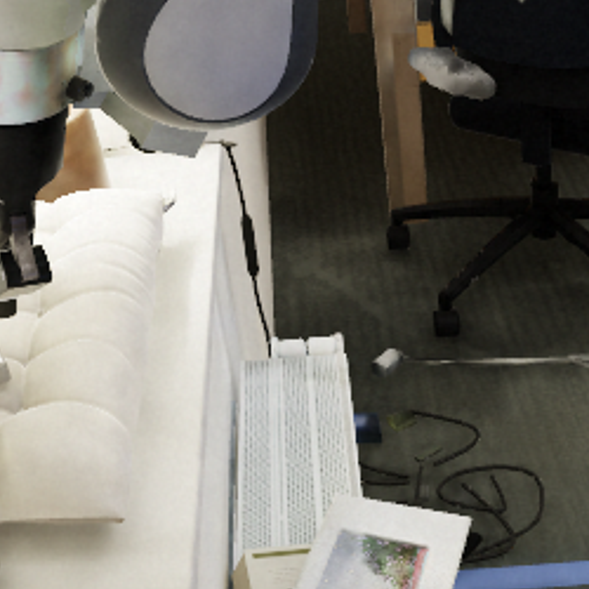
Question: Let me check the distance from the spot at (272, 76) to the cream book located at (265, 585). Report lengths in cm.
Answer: 51.1

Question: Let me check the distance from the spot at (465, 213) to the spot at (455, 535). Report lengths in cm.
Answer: 164.4

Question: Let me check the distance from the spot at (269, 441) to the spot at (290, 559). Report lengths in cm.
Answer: 22.7

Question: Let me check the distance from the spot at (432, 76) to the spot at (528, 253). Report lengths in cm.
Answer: 52.6

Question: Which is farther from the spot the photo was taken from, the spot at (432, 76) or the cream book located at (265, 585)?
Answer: spot at (432, 76)

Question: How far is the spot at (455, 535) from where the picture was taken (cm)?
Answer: 101.0

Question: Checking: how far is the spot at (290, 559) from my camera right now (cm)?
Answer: 98.7

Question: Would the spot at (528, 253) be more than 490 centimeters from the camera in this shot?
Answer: No.

